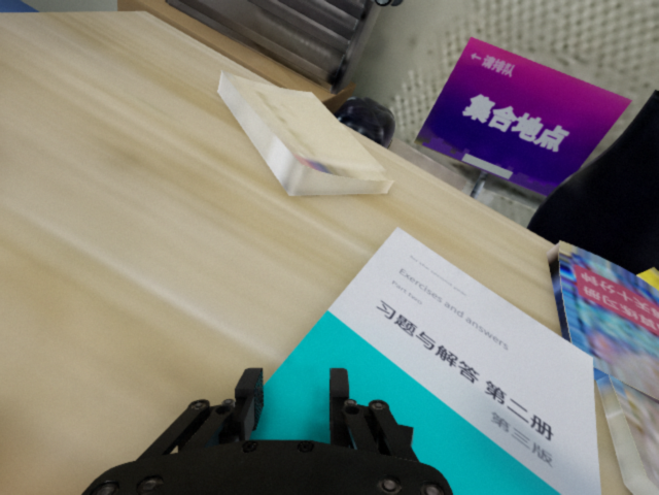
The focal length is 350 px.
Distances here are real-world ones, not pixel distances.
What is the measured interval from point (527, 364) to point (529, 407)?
3.6 centimetres

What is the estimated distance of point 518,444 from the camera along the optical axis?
20.2 centimetres

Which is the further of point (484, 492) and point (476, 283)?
point (476, 283)

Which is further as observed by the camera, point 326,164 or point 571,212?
point 571,212

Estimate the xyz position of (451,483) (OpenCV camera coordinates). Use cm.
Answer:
(6.0, 11.7, 17.2)

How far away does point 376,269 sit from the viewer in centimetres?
26.5

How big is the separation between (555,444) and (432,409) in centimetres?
8.5

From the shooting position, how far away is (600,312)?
361 millimetres

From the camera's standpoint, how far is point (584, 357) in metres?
0.28

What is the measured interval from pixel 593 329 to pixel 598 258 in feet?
0.44

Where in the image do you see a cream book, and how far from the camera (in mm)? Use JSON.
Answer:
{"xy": [338, 166], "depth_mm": 348}

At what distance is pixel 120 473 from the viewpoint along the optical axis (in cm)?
9.0

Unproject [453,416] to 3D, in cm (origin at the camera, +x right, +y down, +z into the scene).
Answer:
(7.1, 9.7, 20.0)

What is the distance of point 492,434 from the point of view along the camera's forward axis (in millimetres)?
200

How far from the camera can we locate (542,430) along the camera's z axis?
21.5 centimetres

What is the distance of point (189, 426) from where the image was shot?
11.6 cm

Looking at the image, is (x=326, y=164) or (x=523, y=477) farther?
(x=326, y=164)

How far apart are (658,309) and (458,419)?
0.36 m
